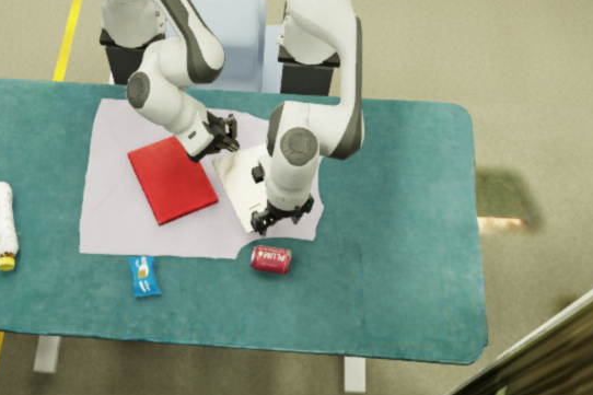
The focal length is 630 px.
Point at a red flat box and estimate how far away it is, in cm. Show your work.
Location: (166, 162)
Opposite edges: (143, 191), (201, 164)
Size in the image = √((201 - 143)² + (191 - 164)²) = 64 px
Physical size ≈ 16.1 cm
Distance from the camera = focal length · physical size / size in the image = 630 · 16.1 / 64 = 158.5 cm
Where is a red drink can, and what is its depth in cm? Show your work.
Location: (265, 254)
Opposite edges: (251, 256), (290, 263)
Size in the image = √((290 - 251)² + (263 - 256)²) = 40 px
Physical size ≈ 9.2 cm
Distance from the camera = focal length · physical size / size in the image = 630 · 9.2 / 40 = 144.9 cm
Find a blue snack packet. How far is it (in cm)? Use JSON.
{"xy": [139, 271], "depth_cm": 148.8}
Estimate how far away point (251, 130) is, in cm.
166.0
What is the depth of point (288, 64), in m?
1.748
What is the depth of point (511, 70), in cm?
258.6
